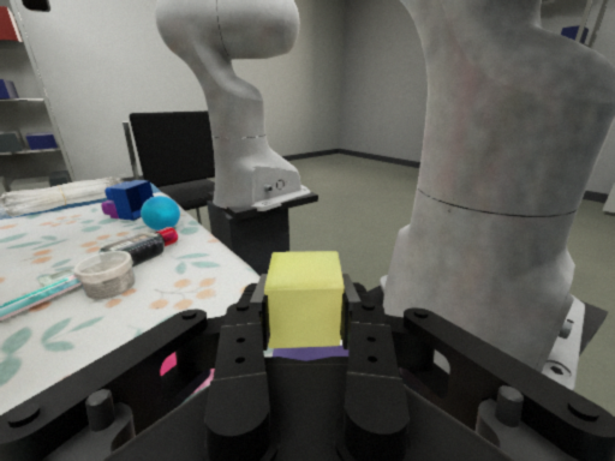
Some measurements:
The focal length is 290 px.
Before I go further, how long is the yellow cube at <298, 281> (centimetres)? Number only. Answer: 4.6
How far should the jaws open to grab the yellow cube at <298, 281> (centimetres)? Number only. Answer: 3.3
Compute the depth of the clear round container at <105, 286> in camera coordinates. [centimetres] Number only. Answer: 34.0
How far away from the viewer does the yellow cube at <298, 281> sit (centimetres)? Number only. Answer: 13.0
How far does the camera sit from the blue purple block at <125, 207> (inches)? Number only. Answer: 22.0
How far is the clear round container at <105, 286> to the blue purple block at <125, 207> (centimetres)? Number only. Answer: 27.0
